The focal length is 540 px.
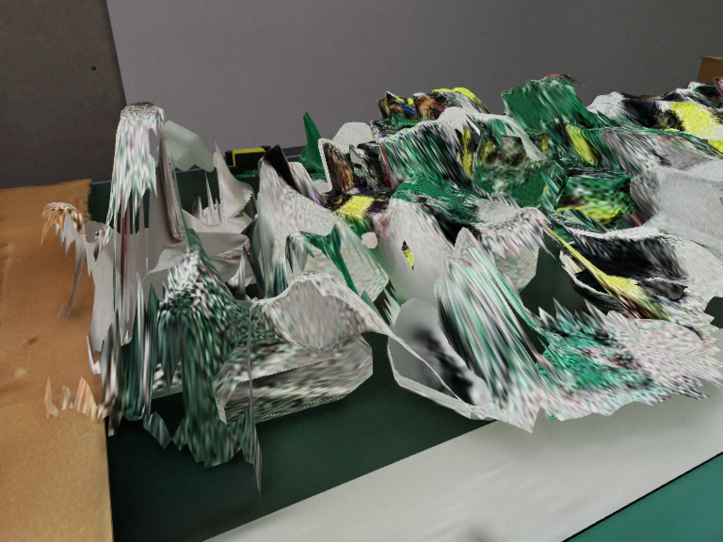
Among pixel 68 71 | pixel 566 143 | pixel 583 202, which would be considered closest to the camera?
pixel 583 202

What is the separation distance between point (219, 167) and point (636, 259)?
0.211 metres

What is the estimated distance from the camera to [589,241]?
24.8 cm

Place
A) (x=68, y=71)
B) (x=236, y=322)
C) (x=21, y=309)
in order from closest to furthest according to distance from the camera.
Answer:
(x=236, y=322) < (x=21, y=309) < (x=68, y=71)

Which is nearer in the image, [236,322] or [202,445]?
[202,445]

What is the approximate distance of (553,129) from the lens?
1.004 ft

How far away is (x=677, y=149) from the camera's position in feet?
0.886

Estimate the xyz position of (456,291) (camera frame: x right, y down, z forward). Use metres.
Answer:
(0.031, 0.007, 0.179)

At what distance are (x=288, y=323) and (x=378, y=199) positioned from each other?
4.13 inches

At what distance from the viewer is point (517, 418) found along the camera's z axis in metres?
0.156

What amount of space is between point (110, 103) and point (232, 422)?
52.1cm

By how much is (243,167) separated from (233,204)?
14.7cm

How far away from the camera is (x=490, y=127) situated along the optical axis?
29.4 centimetres

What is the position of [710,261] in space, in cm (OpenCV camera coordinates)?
(14.0, -0.4, 21.9)

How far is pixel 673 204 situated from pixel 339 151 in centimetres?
16.5

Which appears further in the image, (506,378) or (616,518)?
(506,378)

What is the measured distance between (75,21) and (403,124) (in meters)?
0.408

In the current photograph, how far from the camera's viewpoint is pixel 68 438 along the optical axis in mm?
163

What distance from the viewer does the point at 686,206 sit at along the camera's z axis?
24.9 cm

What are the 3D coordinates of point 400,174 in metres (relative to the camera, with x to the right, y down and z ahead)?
(0.019, -0.048, 0.268)

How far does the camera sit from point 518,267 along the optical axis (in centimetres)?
22.3

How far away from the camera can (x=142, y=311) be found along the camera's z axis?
0.186 metres

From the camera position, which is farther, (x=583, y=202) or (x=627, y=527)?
(x=583, y=202)
